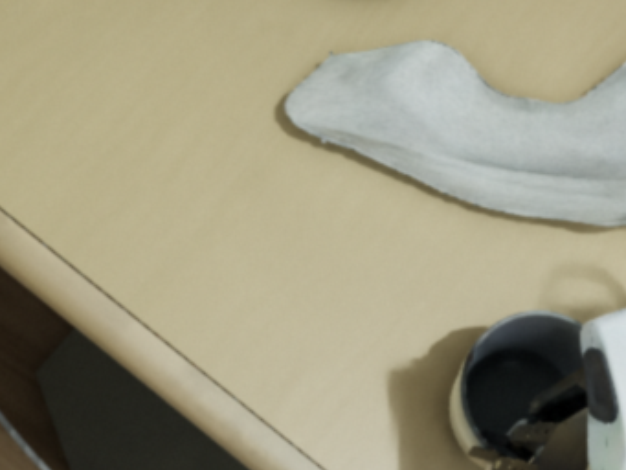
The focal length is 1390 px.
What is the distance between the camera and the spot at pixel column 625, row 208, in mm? 854
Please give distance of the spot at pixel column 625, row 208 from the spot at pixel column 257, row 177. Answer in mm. 232
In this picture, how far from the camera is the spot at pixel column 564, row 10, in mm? 948
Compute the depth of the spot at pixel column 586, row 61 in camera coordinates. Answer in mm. 938
